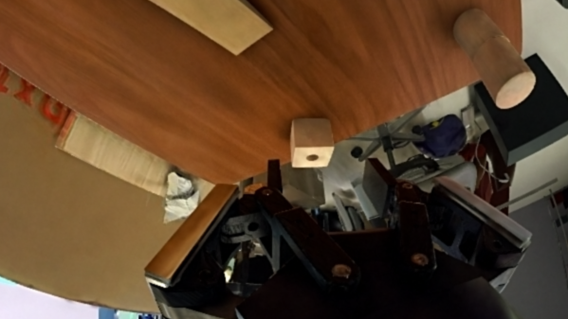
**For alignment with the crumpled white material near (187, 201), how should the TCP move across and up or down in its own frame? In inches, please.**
It's 5.1in left and 3.6in down in the gripper's frame.

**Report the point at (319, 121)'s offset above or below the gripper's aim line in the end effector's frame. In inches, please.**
In the tool frame, the vertical correction needed to align with the point at (319, 121) is 0.7in up.

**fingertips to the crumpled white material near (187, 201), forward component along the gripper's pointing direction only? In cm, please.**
10.7cm more.

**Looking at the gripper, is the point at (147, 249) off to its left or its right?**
From what I can see, left.

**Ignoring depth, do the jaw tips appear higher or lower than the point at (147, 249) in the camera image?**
In the camera image, the jaw tips appear higher than the point at (147, 249).

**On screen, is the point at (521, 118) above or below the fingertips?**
The point at (521, 118) appears above the fingertips in the image.

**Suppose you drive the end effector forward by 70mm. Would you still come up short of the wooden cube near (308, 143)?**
No.

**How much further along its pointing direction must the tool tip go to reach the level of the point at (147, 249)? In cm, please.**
About 5.1cm, forward only.

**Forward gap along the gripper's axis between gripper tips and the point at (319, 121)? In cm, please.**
5.1cm in the pointing direction.

